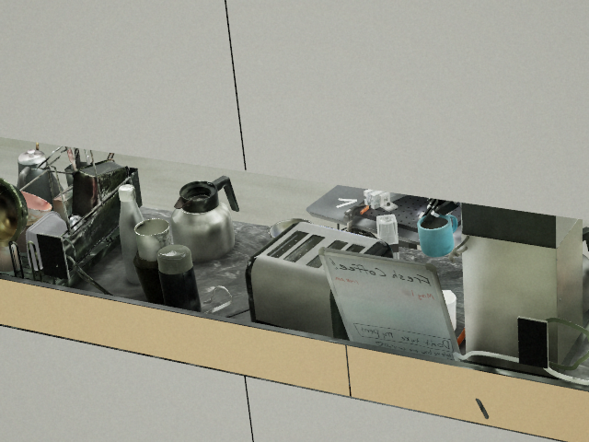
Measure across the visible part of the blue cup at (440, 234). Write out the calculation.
Physical size ≈ 8.3 cm
Edge pixels: (419, 238), (452, 233)
Apparent size = √((452 − 419)² + (238 − 233)²) = 33 px
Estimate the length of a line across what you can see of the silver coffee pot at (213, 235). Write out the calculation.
Physical size ≈ 21.5 cm
Edge pixels: (196, 180), (213, 259)
Apparent size = √((213 − 196)² + (259 − 180)²) = 81 px
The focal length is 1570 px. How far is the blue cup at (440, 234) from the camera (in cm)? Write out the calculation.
Depth = focal length × physical size ÷ apparent size = 1570 × 8.3 ÷ 33 = 394.9 cm
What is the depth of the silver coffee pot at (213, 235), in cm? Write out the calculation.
Depth = focal length × physical size ÷ apparent size = 1570 × 21.5 ÷ 81 = 416.7 cm
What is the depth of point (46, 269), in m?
3.819
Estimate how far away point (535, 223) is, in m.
3.303
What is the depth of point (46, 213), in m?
4.089
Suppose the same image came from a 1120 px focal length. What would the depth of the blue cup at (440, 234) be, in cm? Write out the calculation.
Depth = focal length × physical size ÷ apparent size = 1120 × 8.3 ÷ 33 = 281.7 cm
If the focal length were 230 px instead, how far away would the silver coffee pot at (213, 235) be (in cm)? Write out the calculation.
Depth = focal length × physical size ÷ apparent size = 230 × 21.5 ÷ 81 = 61.0 cm
